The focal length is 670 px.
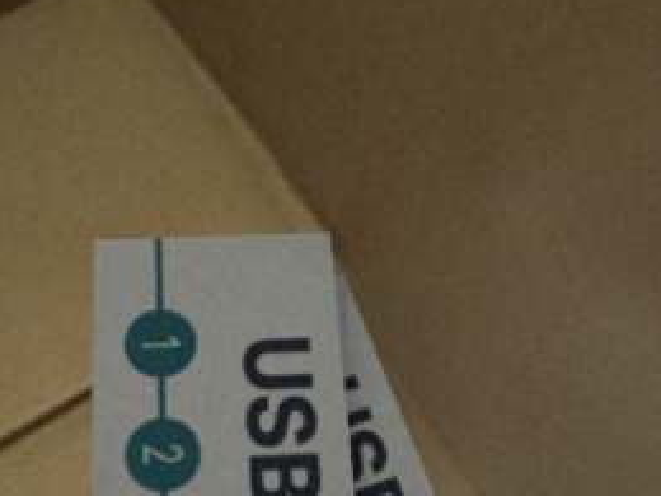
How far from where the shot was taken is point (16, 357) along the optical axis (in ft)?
0.73

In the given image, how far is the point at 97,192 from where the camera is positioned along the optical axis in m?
0.26

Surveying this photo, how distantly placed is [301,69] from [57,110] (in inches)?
4.79

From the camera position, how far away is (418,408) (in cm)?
23.9

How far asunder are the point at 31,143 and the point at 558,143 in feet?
0.67

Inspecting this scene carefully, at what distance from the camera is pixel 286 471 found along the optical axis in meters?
0.17

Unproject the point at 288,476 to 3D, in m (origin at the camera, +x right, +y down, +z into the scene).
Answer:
(-0.011, 0.060, 0.169)

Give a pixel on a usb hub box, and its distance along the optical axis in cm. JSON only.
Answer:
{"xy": [232, 319], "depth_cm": 18.5}

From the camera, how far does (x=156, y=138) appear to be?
26.9cm

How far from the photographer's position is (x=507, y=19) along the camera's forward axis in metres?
0.13

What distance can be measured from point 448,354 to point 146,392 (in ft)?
0.29

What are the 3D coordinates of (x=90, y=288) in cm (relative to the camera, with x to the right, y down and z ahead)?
(-8.8, 1.5, 23.8)

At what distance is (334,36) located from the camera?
175 millimetres

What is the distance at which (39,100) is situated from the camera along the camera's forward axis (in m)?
0.27
